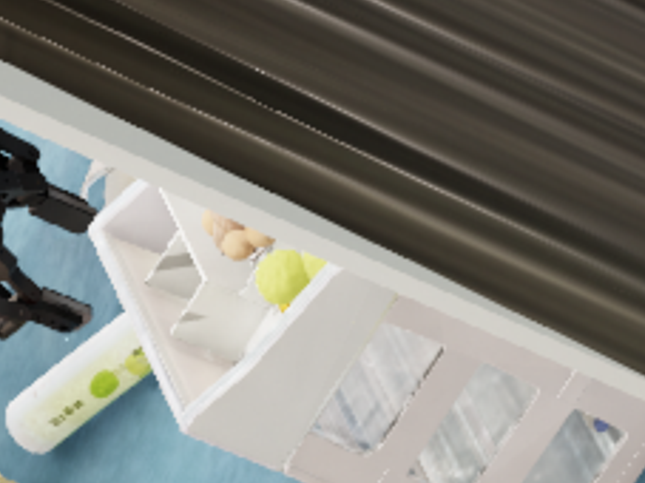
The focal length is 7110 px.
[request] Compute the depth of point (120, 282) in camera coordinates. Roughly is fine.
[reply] 3.8 metres
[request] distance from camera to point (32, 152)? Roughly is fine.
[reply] 4.2 metres
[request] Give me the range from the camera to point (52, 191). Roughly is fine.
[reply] 4.2 metres
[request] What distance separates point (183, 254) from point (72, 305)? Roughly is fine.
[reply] 0.4 metres
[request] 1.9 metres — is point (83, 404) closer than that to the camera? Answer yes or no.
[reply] no
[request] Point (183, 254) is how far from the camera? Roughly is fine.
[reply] 3.8 metres
